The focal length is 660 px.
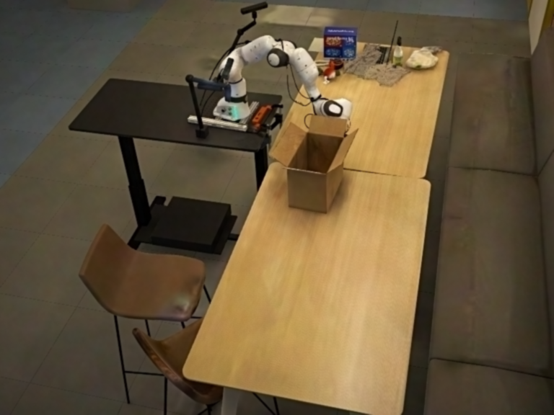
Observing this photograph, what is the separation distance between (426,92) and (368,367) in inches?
87.07

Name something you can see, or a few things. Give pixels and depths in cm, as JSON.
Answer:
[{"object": "stool", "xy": [131, 276], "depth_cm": 351.7}, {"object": "white bag", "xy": [421, 60], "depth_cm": 454.8}, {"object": "brown carton box", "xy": [327, 132], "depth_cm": 355.1}]

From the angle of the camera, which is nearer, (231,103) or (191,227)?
(231,103)

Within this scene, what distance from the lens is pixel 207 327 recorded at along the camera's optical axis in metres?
2.926

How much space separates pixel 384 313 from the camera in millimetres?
2946

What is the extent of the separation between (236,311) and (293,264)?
1.279 ft

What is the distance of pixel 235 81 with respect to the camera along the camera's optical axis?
3.783 meters

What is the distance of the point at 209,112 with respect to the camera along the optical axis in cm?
406.8

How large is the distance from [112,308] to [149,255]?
41.4 centimetres

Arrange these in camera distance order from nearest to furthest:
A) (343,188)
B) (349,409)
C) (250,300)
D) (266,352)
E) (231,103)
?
(349,409)
(266,352)
(250,300)
(343,188)
(231,103)

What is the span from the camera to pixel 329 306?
2.988 metres

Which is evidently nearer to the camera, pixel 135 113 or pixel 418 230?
pixel 418 230

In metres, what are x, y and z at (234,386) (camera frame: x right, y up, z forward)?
(-0.171, -0.726, 2.689)

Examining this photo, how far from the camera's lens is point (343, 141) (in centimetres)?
348.8

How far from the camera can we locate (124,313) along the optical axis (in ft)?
10.869

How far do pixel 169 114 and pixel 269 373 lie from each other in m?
1.958

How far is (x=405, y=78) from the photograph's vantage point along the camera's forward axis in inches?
176.27

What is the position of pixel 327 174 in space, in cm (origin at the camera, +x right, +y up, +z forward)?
(25.0, 16.4, 331.1)
